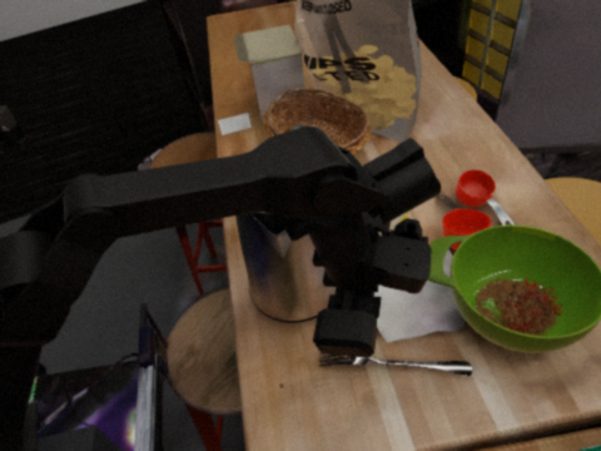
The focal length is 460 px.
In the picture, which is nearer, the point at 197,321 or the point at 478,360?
the point at 478,360

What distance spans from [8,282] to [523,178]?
2.774ft

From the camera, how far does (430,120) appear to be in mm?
1040

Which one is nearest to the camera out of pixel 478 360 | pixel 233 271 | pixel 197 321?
pixel 478 360

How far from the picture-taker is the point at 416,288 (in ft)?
1.59

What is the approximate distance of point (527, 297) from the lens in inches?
27.09

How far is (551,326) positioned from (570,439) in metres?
0.15

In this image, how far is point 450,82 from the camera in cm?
114.3

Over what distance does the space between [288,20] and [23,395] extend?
1389 millimetres

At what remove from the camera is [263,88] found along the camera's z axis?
3.411ft

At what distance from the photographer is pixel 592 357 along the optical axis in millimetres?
630

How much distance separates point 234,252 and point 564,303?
51.4 centimetres

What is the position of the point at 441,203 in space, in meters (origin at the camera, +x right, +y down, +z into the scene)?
(0.256, -0.040, 0.858)

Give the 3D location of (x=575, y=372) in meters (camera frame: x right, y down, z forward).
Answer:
(0.355, 0.190, 0.618)

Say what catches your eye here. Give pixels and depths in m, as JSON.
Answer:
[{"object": "metal fork", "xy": [463, 368], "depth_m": 0.632}, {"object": "green bowl", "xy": [571, 286], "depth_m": 0.666}, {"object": "smaller red measuring cup", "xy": [475, 189], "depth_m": 0.858}]

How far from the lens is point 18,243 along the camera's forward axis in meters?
0.35

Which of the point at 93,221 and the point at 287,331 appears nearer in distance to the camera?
the point at 93,221

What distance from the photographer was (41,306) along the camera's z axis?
1.091 feet
